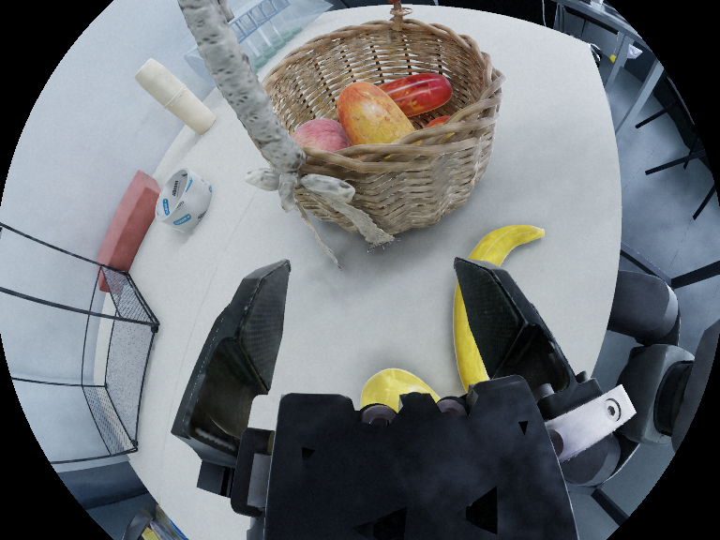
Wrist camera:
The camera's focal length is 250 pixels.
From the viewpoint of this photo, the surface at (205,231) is 294 millimetres away.
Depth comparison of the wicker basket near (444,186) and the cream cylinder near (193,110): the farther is the cream cylinder.
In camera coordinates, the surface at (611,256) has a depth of 152 millimetres.
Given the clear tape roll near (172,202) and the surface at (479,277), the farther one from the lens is the clear tape roll near (172,202).
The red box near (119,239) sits 309 millimetres from the camera.
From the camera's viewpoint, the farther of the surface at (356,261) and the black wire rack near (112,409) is the black wire rack near (112,409).
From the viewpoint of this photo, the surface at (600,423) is 25 millimetres away.
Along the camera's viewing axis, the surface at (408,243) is 212 millimetres out.
